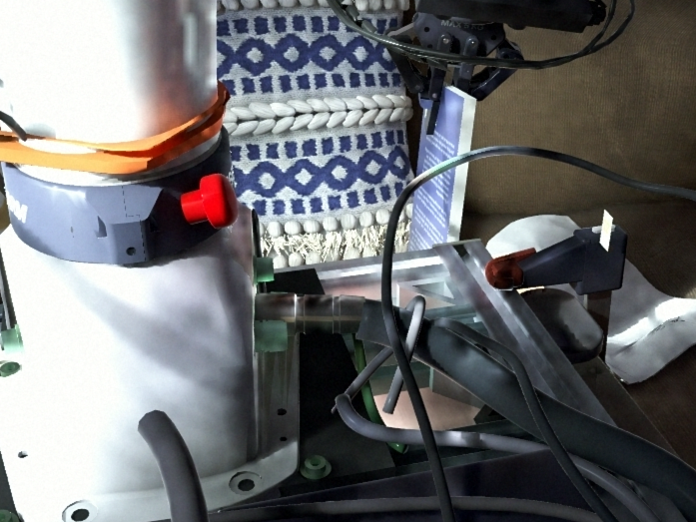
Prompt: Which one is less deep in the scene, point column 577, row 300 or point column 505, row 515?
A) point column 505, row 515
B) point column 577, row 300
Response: A)

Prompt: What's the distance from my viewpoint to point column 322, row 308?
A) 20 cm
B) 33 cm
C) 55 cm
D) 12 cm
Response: C)

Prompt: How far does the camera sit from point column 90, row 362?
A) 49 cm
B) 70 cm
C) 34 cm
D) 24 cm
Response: A)

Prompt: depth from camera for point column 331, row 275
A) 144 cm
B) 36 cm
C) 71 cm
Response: C)

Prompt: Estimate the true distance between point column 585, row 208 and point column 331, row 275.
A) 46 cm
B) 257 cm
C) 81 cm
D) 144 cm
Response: C)

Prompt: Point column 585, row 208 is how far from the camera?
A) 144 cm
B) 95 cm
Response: A)

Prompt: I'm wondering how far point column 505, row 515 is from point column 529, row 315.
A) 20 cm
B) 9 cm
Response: A)

